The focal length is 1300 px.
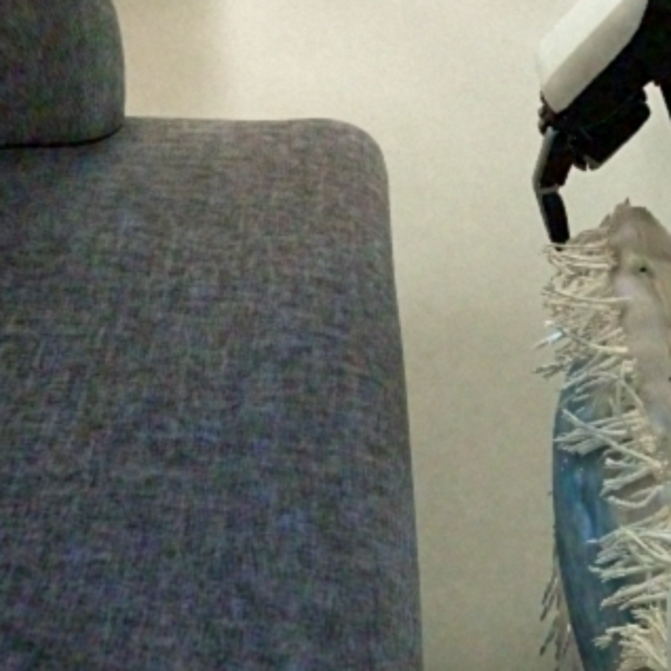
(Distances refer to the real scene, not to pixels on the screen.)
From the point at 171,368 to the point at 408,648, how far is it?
0.642ft

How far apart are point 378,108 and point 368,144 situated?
83.4 centimetres

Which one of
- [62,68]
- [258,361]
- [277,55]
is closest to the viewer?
[258,361]

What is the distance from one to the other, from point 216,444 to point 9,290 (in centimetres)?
17.8

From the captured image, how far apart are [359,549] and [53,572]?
0.137 meters

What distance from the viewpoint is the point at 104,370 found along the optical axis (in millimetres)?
686

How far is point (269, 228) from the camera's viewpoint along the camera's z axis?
2.621ft

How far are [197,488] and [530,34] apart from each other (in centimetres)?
139.7

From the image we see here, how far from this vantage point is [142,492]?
2.031ft

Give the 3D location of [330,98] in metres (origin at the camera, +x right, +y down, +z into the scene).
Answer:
(-0.007, -0.325, 1.753)

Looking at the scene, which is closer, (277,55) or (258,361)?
(258,361)

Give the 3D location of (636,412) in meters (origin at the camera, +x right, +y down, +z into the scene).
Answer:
(0.169, 0.043, 0.735)

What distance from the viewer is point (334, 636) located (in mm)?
570

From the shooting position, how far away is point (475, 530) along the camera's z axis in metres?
1.169

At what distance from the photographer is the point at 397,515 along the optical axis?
2.094 feet

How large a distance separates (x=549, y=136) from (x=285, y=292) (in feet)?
0.669

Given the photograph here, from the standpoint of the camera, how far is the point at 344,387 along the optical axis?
27.07 inches

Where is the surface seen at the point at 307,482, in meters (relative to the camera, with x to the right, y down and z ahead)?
(-0.014, 0.069, 0.631)

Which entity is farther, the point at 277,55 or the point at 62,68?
the point at 277,55

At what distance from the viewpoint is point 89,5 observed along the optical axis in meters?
0.847

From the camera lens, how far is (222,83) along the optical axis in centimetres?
179.4

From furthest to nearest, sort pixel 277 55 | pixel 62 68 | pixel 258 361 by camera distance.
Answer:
pixel 277 55
pixel 62 68
pixel 258 361
